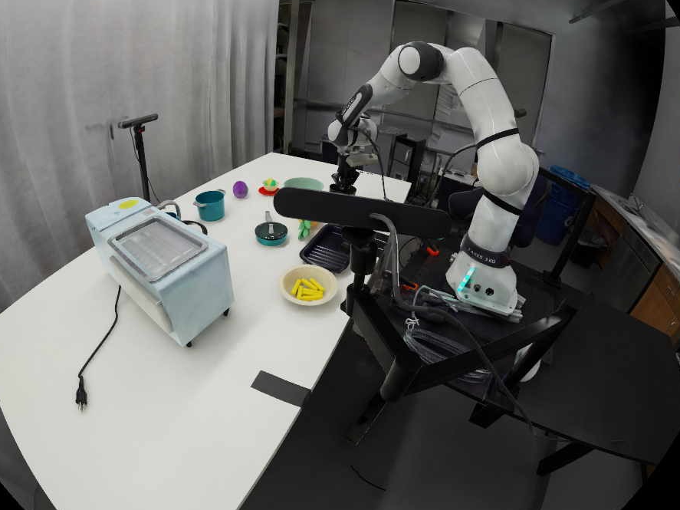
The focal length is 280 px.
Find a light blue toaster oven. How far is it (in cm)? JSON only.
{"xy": [202, 285], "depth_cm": 53.7}
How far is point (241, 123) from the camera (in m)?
1.738
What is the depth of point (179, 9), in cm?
94.4
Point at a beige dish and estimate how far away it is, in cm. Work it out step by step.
Pixel: (290, 278)
Opposite edges: (277, 285), (337, 285)
Apparent size = 337 - 277 = 60 px
Actual size ~ 15.8 cm
Depth = focal length * actual size / apparent size = 280 * 15.8 / 60 = 73.7 cm
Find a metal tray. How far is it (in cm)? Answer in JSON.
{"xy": [157, 255], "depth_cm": 52.7}
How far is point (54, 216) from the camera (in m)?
0.754
